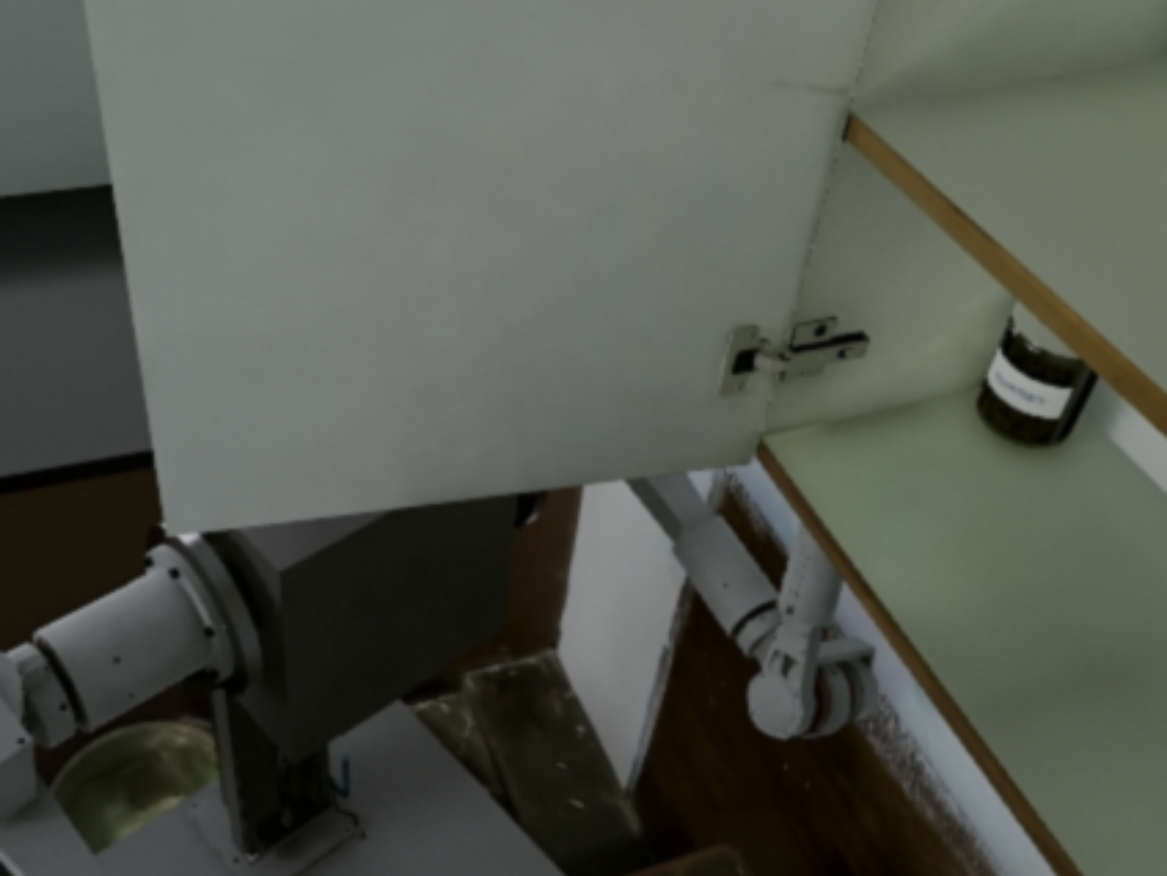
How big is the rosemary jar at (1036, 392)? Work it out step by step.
True span: about 7.8 cm
Opposite edges: (988, 368), (1081, 415)
Apparent span = sqrt((1081 - 988)^2 + (415 - 368)^2) = 104 px
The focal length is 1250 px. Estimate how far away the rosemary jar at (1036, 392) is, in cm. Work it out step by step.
Depth = focal length * true span / apparent span = 1250 * 7.8 / 104 = 93.8 cm
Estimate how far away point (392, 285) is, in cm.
79.7
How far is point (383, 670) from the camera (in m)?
1.211
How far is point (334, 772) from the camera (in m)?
1.898
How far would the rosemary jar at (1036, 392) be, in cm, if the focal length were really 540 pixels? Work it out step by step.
Depth = focal length * true span / apparent span = 540 * 7.8 / 104 = 40.5 cm
